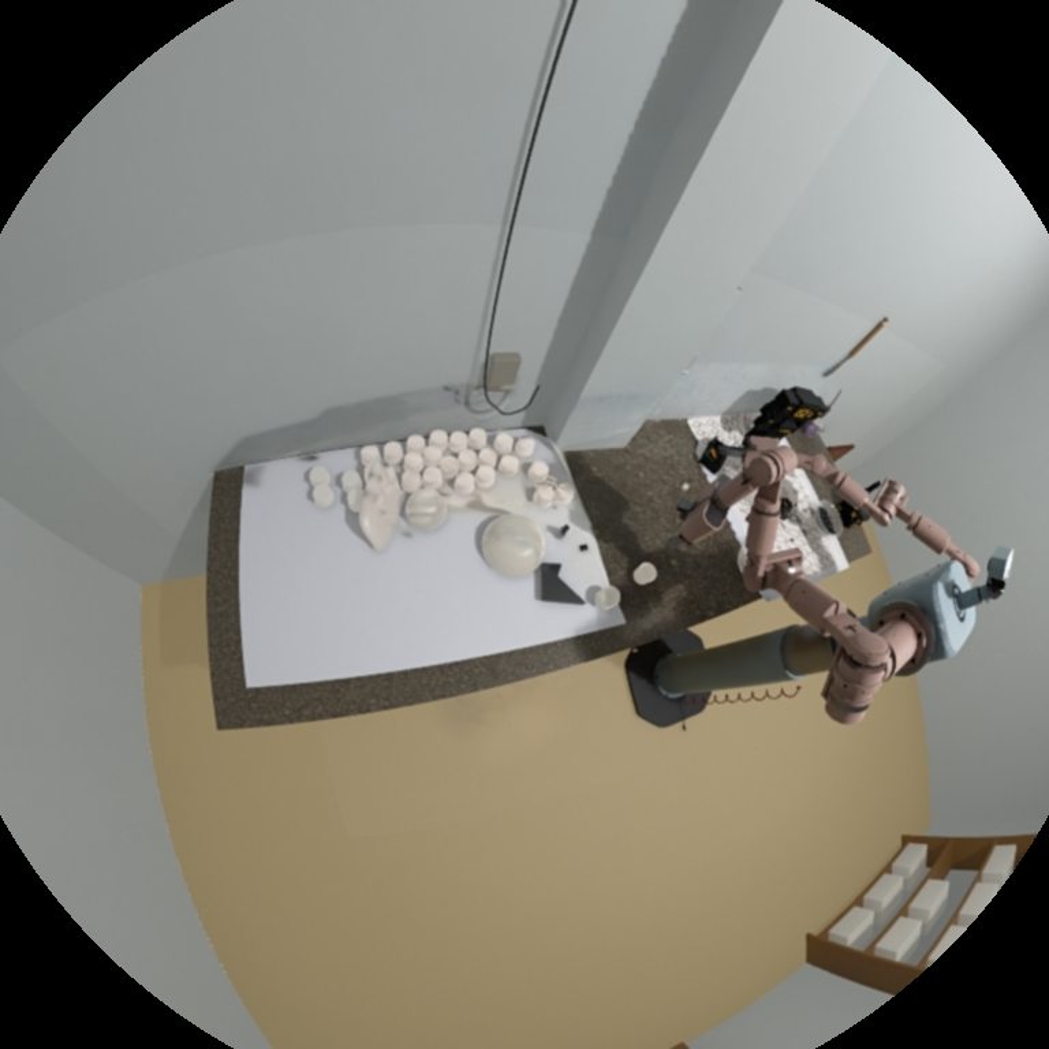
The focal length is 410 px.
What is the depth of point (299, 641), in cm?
80.9
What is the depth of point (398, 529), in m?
0.967
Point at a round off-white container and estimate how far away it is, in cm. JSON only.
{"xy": [430, 516], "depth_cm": 94.4}
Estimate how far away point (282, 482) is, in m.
0.942
